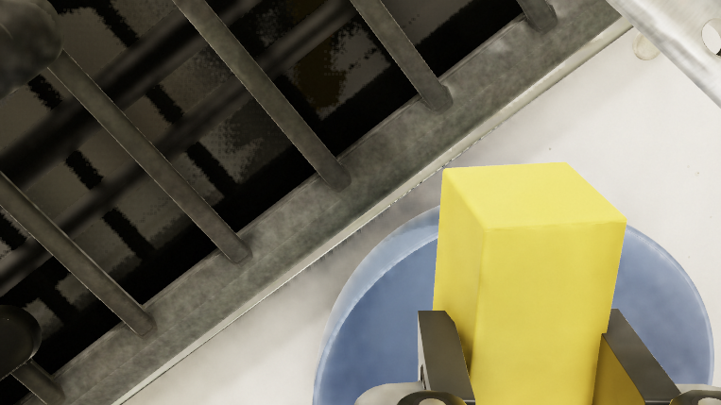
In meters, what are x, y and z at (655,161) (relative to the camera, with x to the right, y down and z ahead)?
(0.138, -0.019, 0.384)

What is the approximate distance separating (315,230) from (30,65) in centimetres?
14.0

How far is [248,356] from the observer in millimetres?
391

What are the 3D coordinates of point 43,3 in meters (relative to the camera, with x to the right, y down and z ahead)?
(-0.096, -0.061, 0.250)

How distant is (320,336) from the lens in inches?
15.44

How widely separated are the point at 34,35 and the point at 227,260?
0.441 feet

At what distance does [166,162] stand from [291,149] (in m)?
0.06

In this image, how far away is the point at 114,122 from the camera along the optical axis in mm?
309

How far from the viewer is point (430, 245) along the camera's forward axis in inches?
14.90

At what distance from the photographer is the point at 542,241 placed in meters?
0.14

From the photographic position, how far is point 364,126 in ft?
1.19

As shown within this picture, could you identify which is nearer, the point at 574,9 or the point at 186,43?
the point at 574,9

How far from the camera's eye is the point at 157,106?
0.35 meters

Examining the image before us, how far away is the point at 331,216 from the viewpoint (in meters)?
0.34

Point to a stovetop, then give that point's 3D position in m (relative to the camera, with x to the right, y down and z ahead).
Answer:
[422, 143], at (0.025, -0.024, 0.329)

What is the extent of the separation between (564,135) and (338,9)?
11.7 cm

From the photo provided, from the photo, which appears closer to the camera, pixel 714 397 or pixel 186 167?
pixel 714 397

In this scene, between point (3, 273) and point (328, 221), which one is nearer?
point (328, 221)
